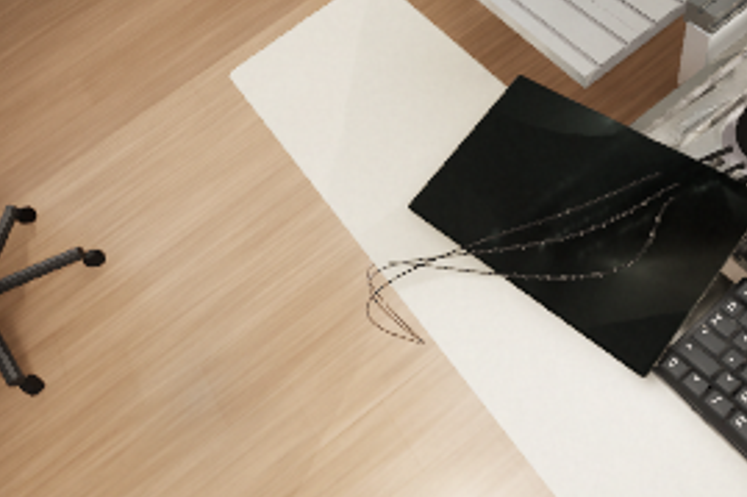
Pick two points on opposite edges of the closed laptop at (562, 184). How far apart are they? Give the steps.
Actual span ≈ 31.2 cm
Endpoints: (477, 124), (707, 288)
Span in the image = √((707 - 477)² + (288 - 124)²) = 282 px
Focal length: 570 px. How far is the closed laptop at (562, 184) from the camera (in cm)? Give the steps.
Depth = focal length · actual span / span in the image = 570 · 31.2 / 282 = 63.1 cm
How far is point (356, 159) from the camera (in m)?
0.734
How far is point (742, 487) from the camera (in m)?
0.481
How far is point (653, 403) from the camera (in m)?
0.526
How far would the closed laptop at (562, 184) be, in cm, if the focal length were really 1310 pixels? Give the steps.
Depth = focal length · actual span / span in the image = 1310 · 31.2 / 282 = 144.9 cm
